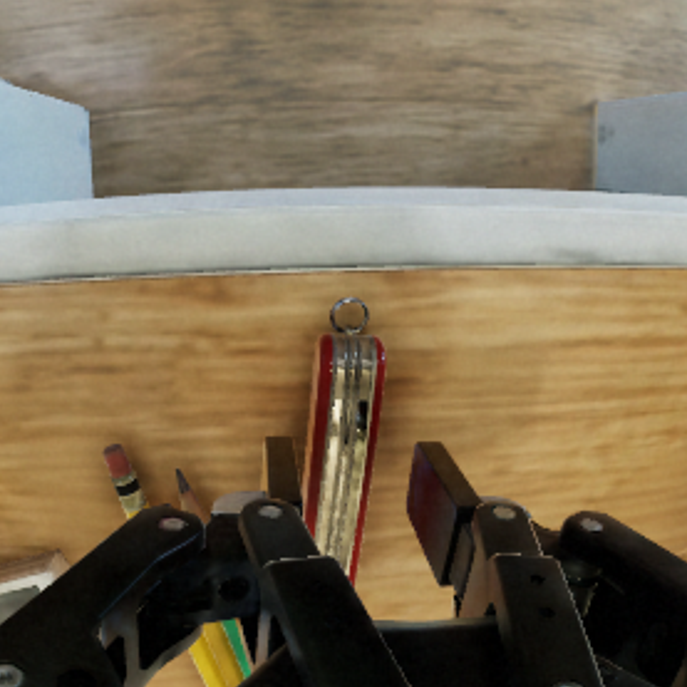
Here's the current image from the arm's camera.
Can you tell how far the long yellow pencil at (125, 484) is from the camera? No need to be exact. Answer in a sentence.
The camera sees the long yellow pencil at (125, 484) at a depth of 7 inches.
Can you tell how far point (561, 407) is from the camera? No need to be exact. Answer in a sentence.
The camera sees point (561, 407) at a depth of 8 inches.
Can you tell how far the red pocketknife at (350, 395) is from the camera? No need to be exact. Answer in a sentence.
The camera sees the red pocketknife at (350, 395) at a depth of 7 inches.
